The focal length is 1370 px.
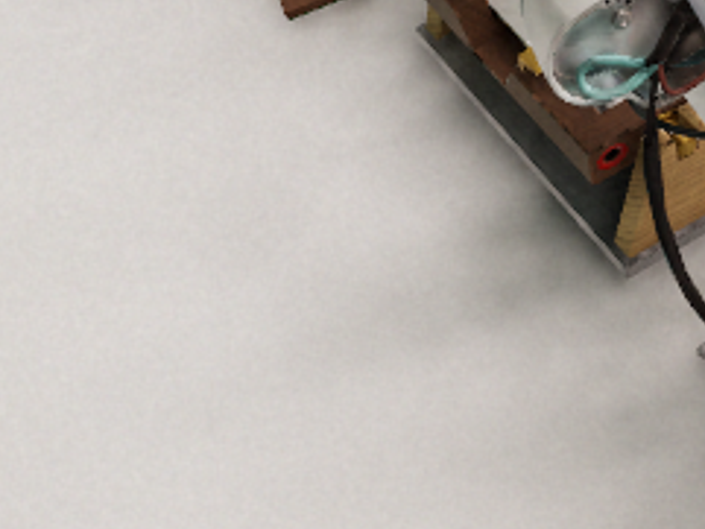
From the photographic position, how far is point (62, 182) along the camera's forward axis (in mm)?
809

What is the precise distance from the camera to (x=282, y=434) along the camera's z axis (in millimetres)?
682

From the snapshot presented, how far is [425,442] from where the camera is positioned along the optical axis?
0.661 meters

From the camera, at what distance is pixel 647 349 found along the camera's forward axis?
0.661 meters

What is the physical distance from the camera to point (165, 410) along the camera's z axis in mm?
705

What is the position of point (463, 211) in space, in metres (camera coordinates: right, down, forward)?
(0.055, -0.027, 0.727)

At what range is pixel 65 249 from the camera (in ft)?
2.560

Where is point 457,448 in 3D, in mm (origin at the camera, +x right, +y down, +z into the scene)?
(48, 86, 656)

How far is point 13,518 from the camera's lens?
69.1cm

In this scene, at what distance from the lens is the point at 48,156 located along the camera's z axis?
2.701 ft

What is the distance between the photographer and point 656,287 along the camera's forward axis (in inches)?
26.68
